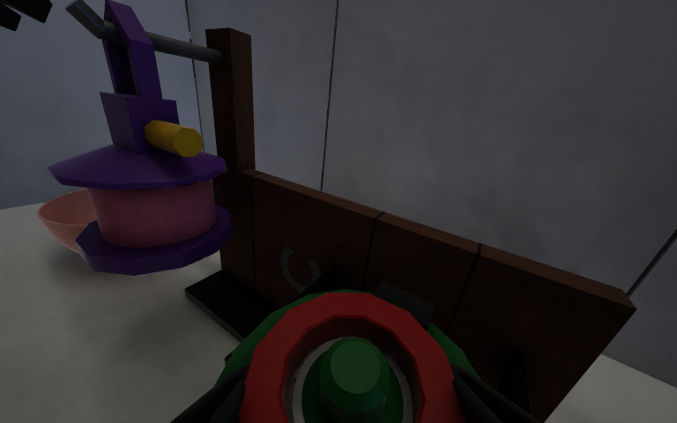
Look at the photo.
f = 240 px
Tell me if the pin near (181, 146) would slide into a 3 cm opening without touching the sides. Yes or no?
yes
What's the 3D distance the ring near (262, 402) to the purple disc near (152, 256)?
approximately 14.1 cm
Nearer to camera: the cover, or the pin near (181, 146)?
the pin
